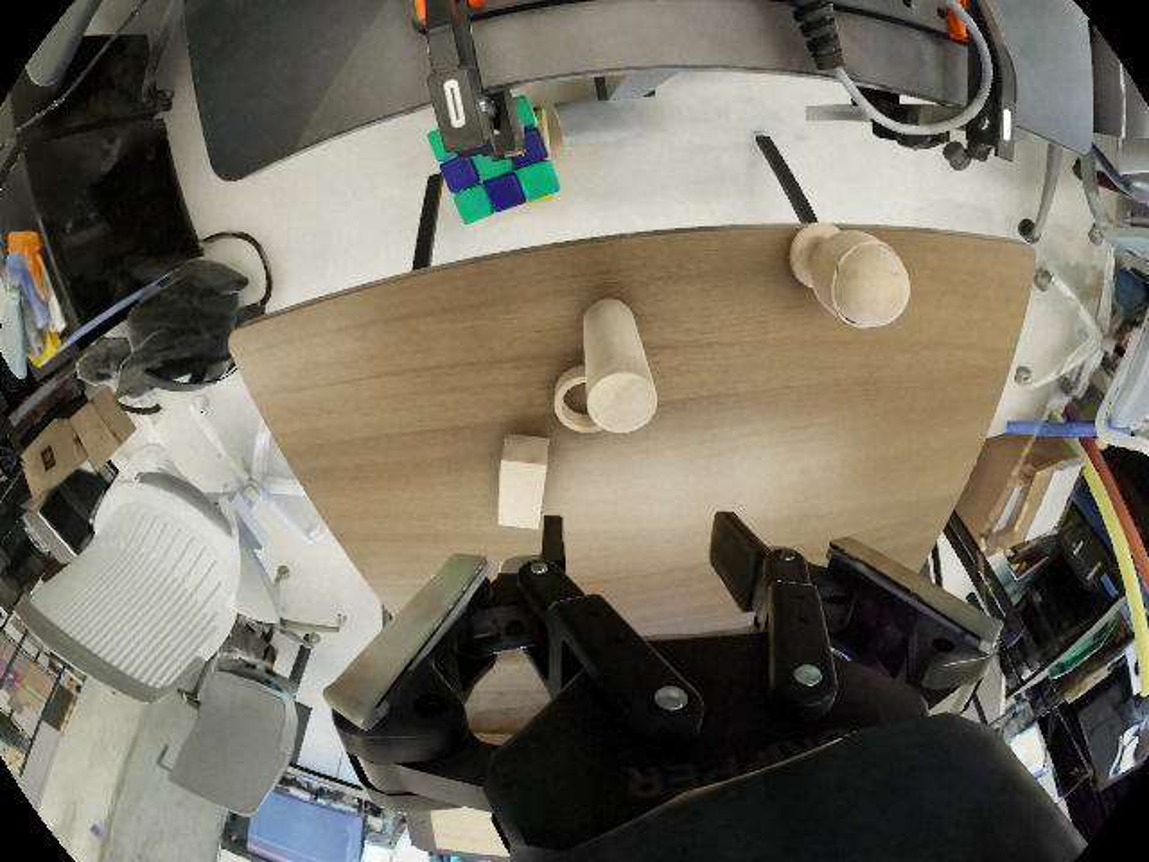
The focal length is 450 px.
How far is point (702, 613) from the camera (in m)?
0.444
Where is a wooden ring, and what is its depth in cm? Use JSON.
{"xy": [570, 378], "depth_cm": 26.7}
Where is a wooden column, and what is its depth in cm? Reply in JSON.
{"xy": [607, 347], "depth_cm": 19.8}
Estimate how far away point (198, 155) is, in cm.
69.0
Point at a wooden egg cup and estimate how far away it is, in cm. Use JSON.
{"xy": [819, 259], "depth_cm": 19.3}
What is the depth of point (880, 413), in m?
0.296
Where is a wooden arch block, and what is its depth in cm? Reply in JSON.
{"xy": [519, 451], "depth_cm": 29.1}
